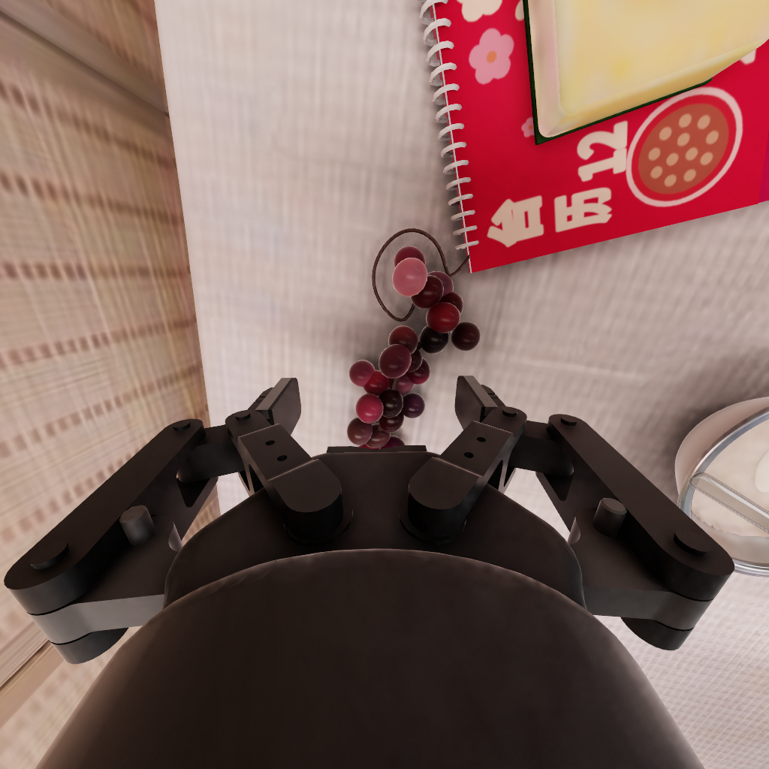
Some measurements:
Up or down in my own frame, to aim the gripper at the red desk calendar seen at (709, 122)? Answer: Up
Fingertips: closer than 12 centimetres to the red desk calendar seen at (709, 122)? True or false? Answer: False
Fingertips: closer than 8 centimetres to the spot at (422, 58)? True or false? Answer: False
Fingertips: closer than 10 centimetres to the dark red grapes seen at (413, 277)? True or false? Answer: True
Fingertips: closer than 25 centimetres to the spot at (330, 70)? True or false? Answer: True
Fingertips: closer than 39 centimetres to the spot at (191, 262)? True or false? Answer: True
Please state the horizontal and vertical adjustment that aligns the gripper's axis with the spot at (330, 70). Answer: Left: 2.5 centimetres; up: 15.9 centimetres
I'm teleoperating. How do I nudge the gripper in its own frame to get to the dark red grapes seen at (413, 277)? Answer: Right: 1.8 centimetres; up: 5.6 centimetres; forward: 1.1 centimetres
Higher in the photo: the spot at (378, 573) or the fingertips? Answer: The fingertips
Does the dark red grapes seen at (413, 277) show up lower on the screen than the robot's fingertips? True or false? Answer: False
